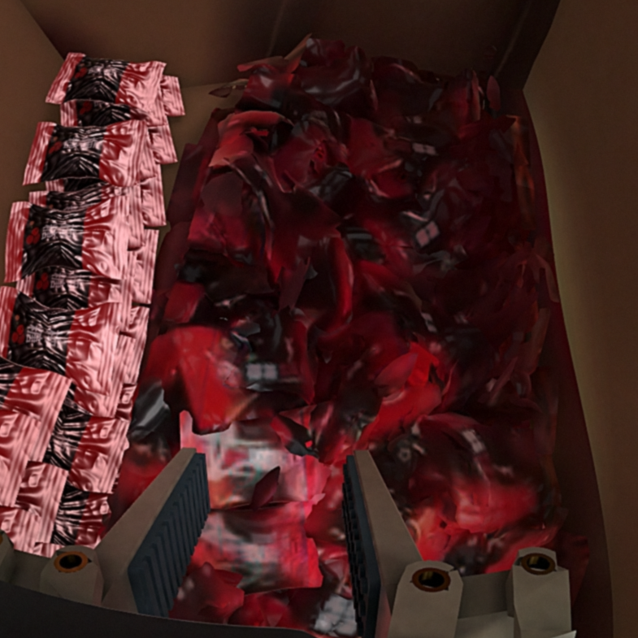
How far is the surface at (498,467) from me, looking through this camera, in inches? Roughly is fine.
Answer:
Approximately 6 inches.
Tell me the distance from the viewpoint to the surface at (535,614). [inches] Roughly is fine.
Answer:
Estimated at 2 inches.
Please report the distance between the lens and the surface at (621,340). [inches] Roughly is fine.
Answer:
Roughly 6 inches from the viewpoint.
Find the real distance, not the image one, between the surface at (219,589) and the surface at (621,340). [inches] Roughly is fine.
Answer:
About 7 inches apart.
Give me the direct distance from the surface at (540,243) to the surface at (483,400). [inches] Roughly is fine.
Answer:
The distance is about 3 inches.
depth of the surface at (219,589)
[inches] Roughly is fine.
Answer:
About 5 inches.
